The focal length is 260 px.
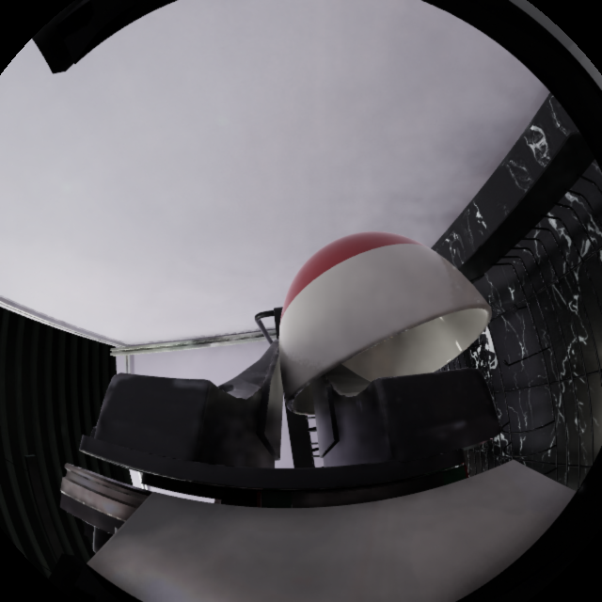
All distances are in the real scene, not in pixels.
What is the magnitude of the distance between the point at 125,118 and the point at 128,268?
10.90 inches

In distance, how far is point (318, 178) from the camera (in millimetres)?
255

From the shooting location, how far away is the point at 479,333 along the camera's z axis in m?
0.115

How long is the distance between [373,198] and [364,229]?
72 mm

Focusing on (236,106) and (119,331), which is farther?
(119,331)

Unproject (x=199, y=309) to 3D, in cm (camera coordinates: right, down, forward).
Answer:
(-24.7, 2.2, 60.1)

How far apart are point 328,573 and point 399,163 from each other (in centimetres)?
30.2

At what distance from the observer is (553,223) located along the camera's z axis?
15.2 cm

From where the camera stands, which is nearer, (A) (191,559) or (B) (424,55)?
(A) (191,559)

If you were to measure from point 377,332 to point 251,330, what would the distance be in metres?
0.834

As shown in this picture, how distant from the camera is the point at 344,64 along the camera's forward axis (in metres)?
0.132

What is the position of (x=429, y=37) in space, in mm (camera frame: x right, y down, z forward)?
(94, -192, 101)

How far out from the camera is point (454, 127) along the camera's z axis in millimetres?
186

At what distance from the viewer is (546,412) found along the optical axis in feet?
0.553

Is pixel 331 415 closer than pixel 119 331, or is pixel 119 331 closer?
pixel 331 415

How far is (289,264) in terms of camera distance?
0.445 metres

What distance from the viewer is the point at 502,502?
1.6 cm
